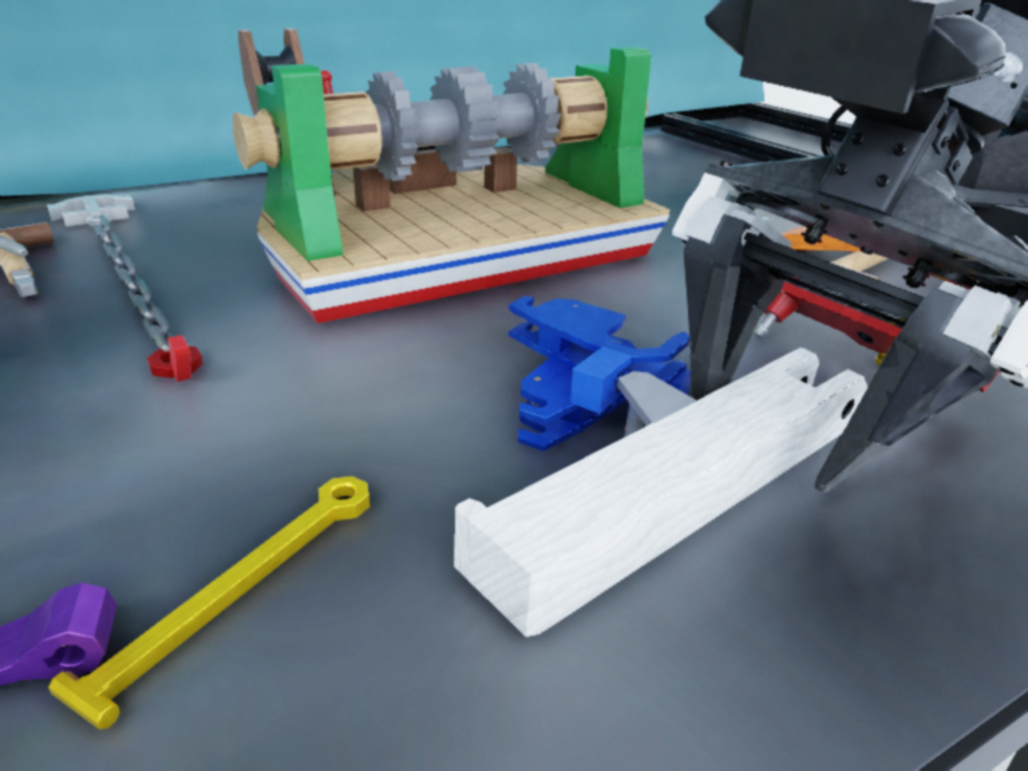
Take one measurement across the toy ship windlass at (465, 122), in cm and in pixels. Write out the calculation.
Actual size ≈ 6.5 cm
Edge pixels: (463, 67), (467, 171)
Size in pixels = √((467 - 463)² + (171 - 67)²) = 104 px
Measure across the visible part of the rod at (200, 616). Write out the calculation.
Actual size ≈ 12.3 cm
Edge pixels: (71, 709), (369, 496)
Size in pixels = √((369 - 71)² + (709 - 496)²) = 366 px
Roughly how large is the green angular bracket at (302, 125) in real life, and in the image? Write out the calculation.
Actual size ≈ 6.6 cm
Edge pixels: (295, 64), (310, 188)
Size in pixels = √((310 - 295)² + (188 - 64)²) = 125 px
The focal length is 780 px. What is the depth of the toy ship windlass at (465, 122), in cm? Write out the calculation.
Distance from the camera = focal length × actual size / size in pixels = 780 × 6.5 / 104 = 48.8 cm
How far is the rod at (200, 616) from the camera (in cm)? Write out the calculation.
Distance from the camera = focal length × actual size / size in pixels = 780 × 12.3 / 366 = 26.2 cm
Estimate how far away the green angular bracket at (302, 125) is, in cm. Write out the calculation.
Distance from the camera = focal length × actual size / size in pixels = 780 × 6.6 / 125 = 41.2 cm
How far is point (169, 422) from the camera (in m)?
0.38
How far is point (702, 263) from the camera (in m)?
0.34
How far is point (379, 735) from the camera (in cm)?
23.3
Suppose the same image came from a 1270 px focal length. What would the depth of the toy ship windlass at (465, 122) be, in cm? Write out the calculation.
Distance from the camera = focal length × actual size / size in pixels = 1270 × 6.5 / 104 = 79.4 cm
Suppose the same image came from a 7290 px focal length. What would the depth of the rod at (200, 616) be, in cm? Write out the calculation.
Distance from the camera = focal length × actual size / size in pixels = 7290 × 12.3 / 366 = 245.0 cm
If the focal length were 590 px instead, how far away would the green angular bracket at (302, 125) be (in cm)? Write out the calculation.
Distance from the camera = focal length × actual size / size in pixels = 590 × 6.6 / 125 = 31.2 cm
